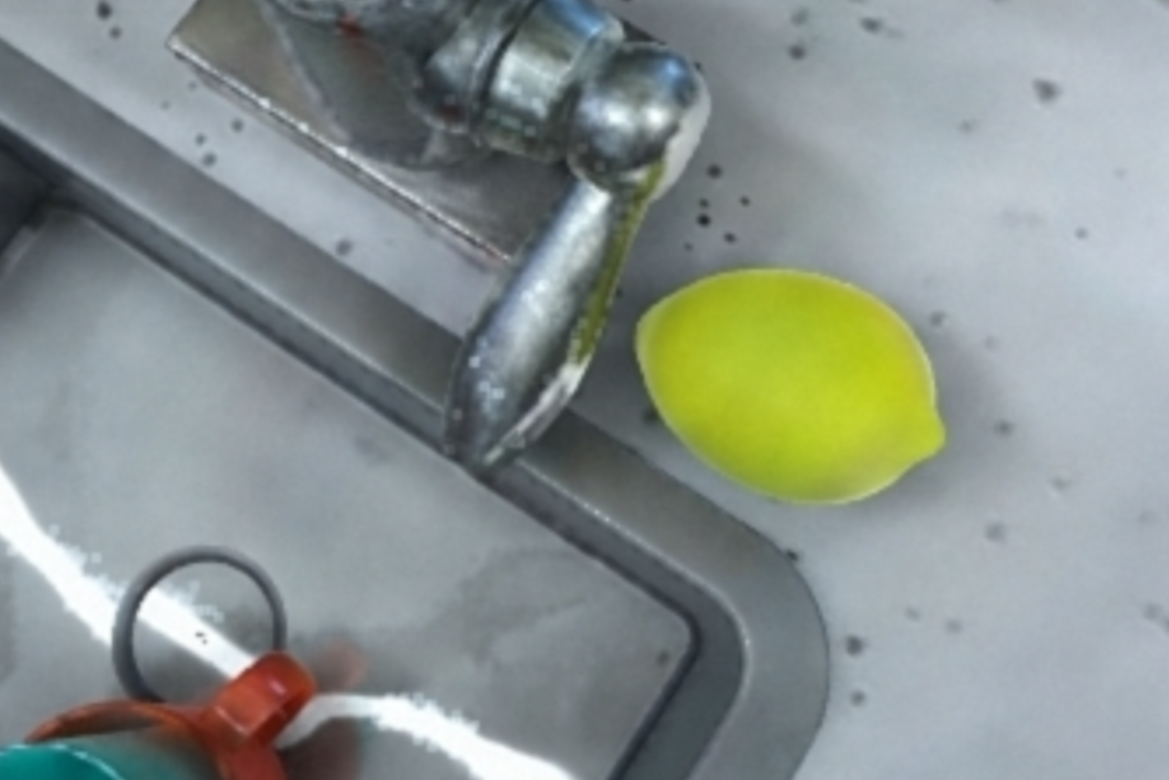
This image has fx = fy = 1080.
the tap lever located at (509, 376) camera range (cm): 17.2
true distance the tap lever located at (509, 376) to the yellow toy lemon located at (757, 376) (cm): 4.0
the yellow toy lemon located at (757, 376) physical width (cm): 4.8
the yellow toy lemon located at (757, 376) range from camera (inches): 6.8
